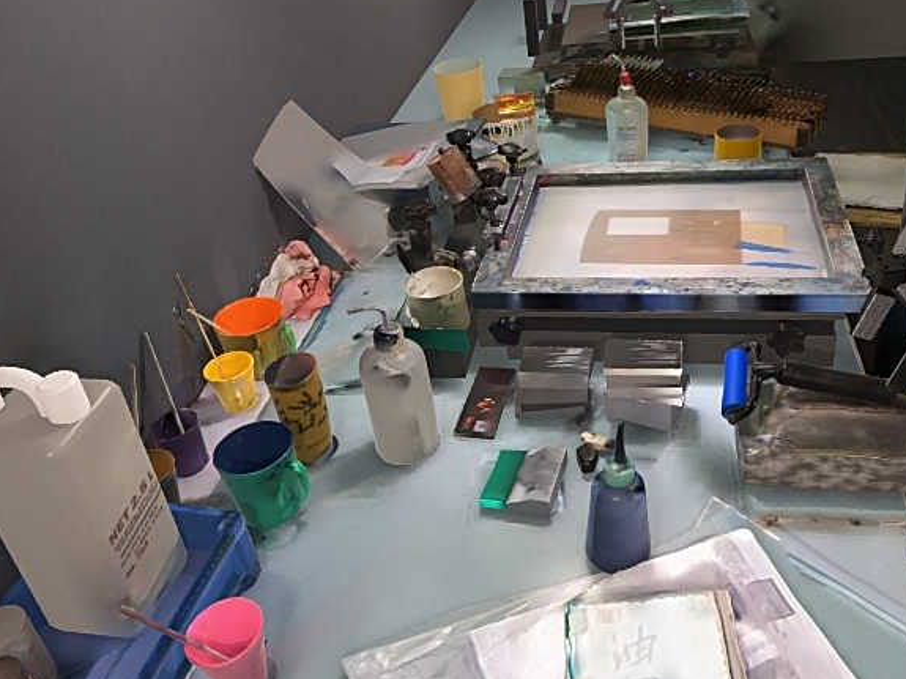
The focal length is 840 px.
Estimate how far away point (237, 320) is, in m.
1.238
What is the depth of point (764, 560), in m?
0.824
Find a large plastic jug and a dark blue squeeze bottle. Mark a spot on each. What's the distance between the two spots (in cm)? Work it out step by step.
Large plastic jug: pixel (62, 487), depth ≈ 72.0 cm
Dark blue squeeze bottle: pixel (604, 542), depth ≈ 83.1 cm
Gap in the image plane ≈ 48.5 cm
Depth gap = 83.1 - 72.0 = 11.1 cm
Total distance = √(gap in the image plane² + depth gap²) = √(48.5² + 11.1²) = 49.8 cm
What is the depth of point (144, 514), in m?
0.820
